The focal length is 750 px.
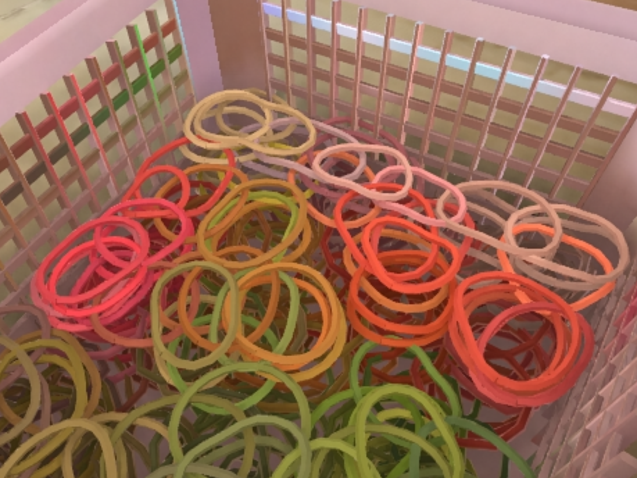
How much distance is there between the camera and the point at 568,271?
0.174 meters

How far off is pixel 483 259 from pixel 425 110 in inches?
1.69

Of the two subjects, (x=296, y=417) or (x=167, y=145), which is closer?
(x=296, y=417)

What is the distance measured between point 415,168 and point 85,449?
0.348ft

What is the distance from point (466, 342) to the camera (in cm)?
16.2

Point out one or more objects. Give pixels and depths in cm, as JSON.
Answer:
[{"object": "yellow-green rubber band", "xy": [392, 389], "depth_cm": 15.5}]

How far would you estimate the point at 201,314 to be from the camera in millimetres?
181

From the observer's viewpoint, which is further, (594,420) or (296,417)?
(296,417)

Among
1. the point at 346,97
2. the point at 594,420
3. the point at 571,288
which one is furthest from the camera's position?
the point at 346,97

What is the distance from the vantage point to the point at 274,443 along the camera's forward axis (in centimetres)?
15.5

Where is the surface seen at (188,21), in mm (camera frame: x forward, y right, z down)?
(209, -37, -62)

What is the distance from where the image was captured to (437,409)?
0.156 metres

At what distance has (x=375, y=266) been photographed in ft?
0.574

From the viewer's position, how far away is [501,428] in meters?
0.163

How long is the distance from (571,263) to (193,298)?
3.75 inches

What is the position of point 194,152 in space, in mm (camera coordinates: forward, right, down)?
(221, -37, -26)

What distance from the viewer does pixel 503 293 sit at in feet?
0.588
